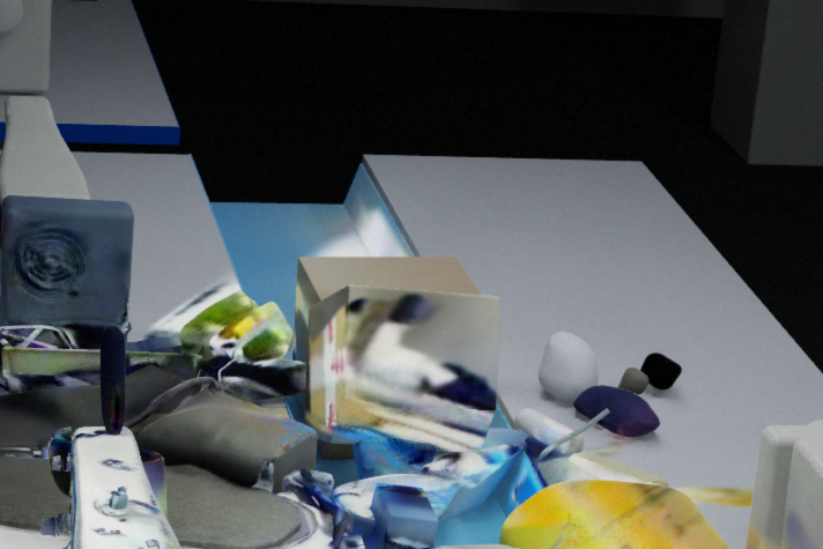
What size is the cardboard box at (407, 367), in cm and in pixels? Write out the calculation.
Real size ≈ 28.4 cm
Endpoints: (307, 361), (496, 374)
Size in the image = √((496 − 307)² + (374 − 361)²) = 189 px
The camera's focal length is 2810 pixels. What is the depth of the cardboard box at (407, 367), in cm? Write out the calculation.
Distance = focal length × real size ÷ size in the image = 2810 × 28.4 ÷ 189 = 422.2 cm
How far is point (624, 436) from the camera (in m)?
4.135
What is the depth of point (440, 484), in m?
3.948
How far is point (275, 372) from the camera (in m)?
4.113
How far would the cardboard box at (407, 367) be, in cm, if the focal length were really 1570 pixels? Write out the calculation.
Distance = focal length × real size ÷ size in the image = 1570 × 28.4 ÷ 189 = 235.9 cm
